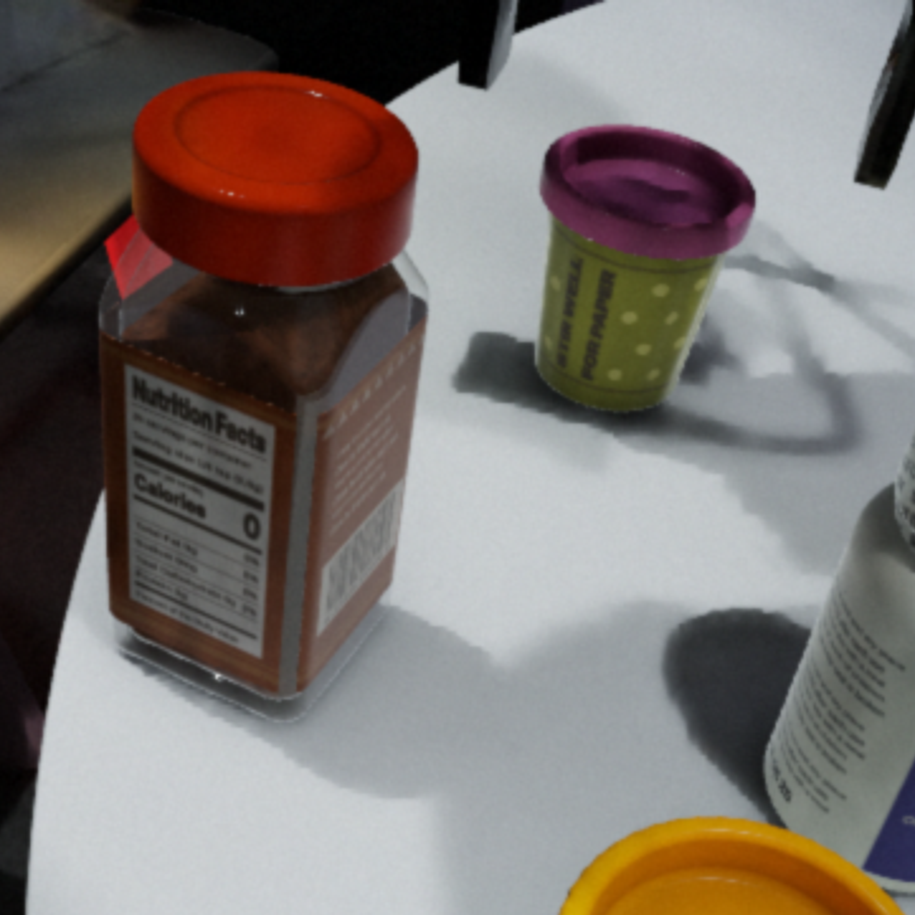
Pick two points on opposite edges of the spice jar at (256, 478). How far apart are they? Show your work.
Real size ≈ 5.5 cm
Opposite edges: (104, 467), (404, 490)
Size in the image = sqrt((404 - 104)^2 + (490 - 467)^2) = 301 px
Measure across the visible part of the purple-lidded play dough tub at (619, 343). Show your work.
Real size ≈ 3.8 cm
Opposite edges: (540, 302), (694, 337)
Size in the image = sqrt((694 - 540)^2 + (337 - 302)^2) = 158 px
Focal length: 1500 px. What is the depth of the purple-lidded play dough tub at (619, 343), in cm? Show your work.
Distance from the camera = focal length * real size / size in the image = 1500 * 3.8 / 158 = 36.1 cm
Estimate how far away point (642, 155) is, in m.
0.371
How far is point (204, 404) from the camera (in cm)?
24.1
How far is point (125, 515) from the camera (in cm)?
26.5
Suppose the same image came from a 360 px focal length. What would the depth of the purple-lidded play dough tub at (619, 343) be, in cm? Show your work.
Distance from the camera = focal length * real size / size in the image = 360 * 3.8 / 158 = 8.7 cm
